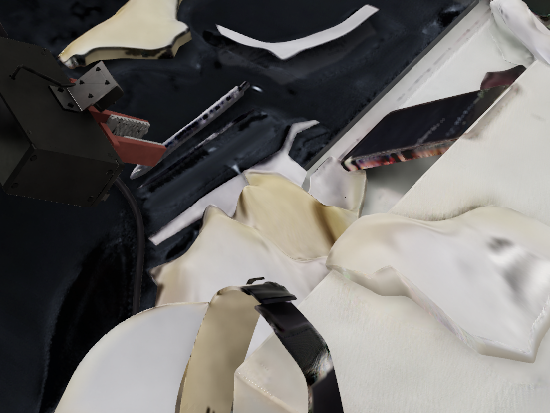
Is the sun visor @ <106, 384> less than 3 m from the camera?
Yep.
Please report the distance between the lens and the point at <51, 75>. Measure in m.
1.68 m.
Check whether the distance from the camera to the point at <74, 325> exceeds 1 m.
Yep.
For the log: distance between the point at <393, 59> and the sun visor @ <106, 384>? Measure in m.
0.44 m.
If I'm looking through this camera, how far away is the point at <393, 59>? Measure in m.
1.89 m.
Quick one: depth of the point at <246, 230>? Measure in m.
1.73 m.
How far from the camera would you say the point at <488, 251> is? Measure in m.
1.61 m.
